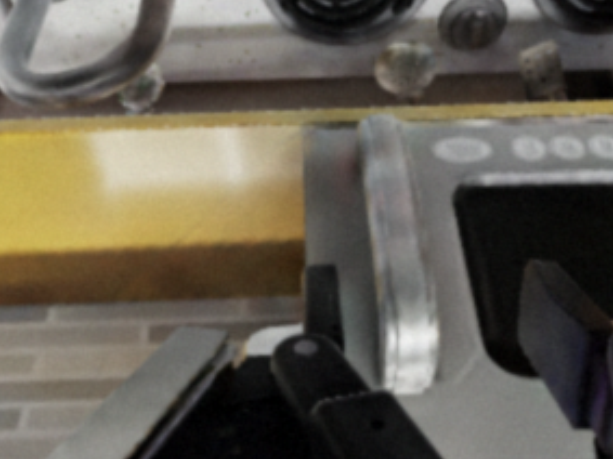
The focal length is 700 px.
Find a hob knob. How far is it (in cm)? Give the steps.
Position in the image: (477, 24)
Edges: (457, 42), (489, 10)
Size in the image = √((489 − 457)² + (42 − 10)²) = 45 px
Real size ≈ 3.4 cm
Depth = focal length × real size / size in the image = 700 × 3.4 / 45 = 52.9 cm
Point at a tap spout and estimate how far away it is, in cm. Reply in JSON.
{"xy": [7, 63], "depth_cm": 37.4}
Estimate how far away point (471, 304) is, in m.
0.25
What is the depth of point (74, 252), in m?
0.37
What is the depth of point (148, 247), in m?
0.37
